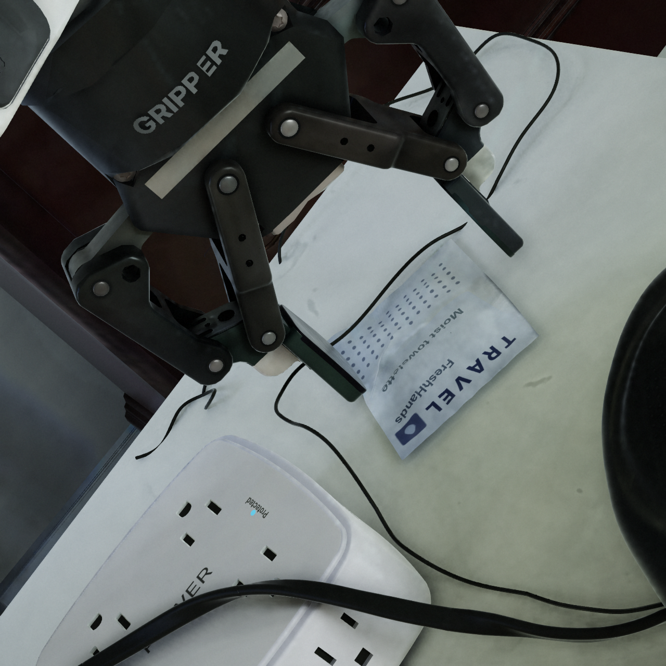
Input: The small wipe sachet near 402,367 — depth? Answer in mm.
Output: 576 mm
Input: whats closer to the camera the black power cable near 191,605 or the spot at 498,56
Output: The black power cable near 191,605
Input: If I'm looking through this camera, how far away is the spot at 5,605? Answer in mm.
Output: 1802 mm
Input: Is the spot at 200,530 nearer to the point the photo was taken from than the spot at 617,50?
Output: Yes
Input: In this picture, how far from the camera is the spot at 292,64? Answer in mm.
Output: 503 mm
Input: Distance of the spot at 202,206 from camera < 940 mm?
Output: Yes
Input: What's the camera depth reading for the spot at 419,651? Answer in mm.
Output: 500 mm
